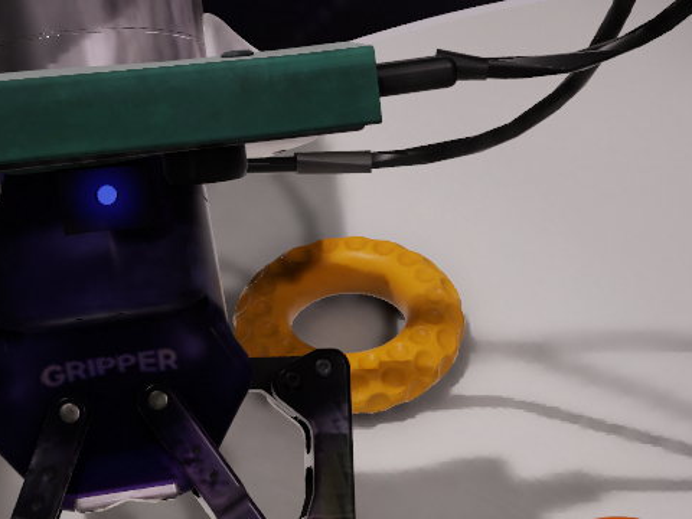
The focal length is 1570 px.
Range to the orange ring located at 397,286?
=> 607 millimeters
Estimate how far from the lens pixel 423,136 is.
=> 703 millimeters
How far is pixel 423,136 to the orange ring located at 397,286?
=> 118 millimeters
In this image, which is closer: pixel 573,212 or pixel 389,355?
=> pixel 389,355
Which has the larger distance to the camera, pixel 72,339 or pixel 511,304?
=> pixel 511,304
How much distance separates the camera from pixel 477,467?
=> 562 millimeters
